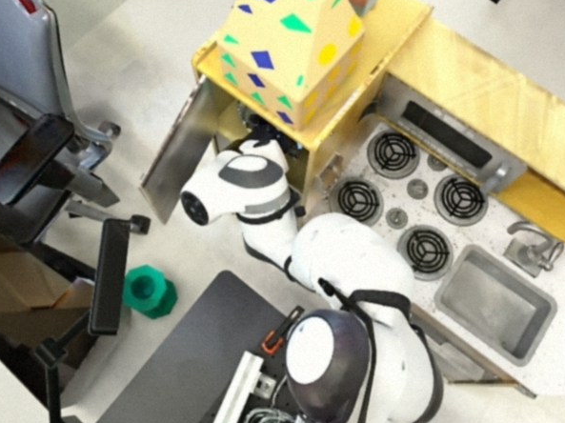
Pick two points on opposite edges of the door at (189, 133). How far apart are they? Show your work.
Physical size ≈ 25.1 cm
Opposite edges: (150, 206), (212, 91)
Size in the image = √((212 - 150)² + (206 - 91)²) = 131 px
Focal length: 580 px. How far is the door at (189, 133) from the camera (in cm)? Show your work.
Depth = focal length × physical size / size in the image = 580 × 25.1 / 131 = 111.1 cm
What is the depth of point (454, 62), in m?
1.114
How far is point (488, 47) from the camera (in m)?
2.302
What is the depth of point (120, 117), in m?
2.100
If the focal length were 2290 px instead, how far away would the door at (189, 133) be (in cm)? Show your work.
Depth = focal length × physical size / size in the image = 2290 × 25.1 / 131 = 438.8 cm
